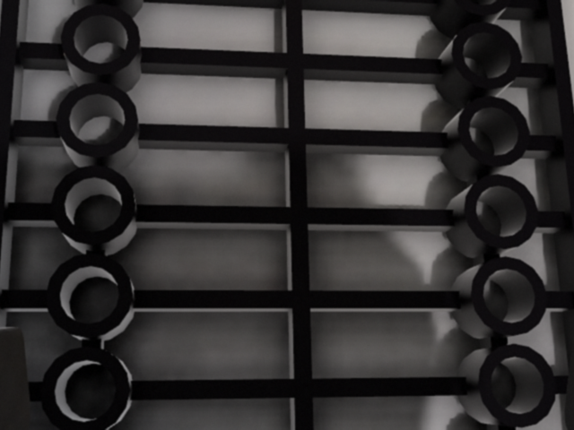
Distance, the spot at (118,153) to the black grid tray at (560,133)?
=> 81 millimetres
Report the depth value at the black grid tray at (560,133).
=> 139 millimetres
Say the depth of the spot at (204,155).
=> 136 millimetres
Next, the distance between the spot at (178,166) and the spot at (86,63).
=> 24 millimetres
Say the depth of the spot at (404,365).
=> 132 millimetres
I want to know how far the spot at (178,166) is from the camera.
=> 134 millimetres
